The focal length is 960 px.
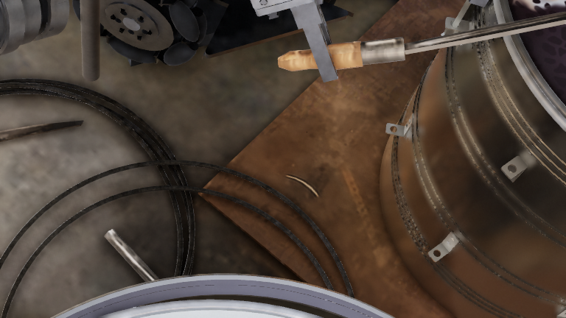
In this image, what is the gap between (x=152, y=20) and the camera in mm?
1167

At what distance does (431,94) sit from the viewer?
3.477 ft

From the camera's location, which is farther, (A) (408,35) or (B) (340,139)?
(A) (408,35)

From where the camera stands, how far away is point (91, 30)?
0.997m

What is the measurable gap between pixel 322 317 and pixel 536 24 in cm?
29.3

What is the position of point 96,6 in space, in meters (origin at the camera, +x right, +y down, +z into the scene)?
(-0.188, -0.154, 0.962)

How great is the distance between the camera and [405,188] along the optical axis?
114.5 cm

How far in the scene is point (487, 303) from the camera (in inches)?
44.07

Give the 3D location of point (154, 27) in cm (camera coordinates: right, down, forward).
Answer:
(-15.8, -16.2, 117.6)

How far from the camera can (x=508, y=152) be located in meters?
0.909

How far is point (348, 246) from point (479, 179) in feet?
0.906

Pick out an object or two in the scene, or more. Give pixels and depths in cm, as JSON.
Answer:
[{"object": "thin brown strip", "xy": [31, 130], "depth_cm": 121.5}, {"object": "file", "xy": [347, 59], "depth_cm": 77.6}]

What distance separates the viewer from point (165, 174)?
3.989 ft

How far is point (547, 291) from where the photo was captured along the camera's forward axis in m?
1.034

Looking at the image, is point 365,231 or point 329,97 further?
point 329,97

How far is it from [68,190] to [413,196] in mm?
413

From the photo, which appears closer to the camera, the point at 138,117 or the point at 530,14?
the point at 530,14

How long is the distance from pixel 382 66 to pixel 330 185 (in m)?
0.205
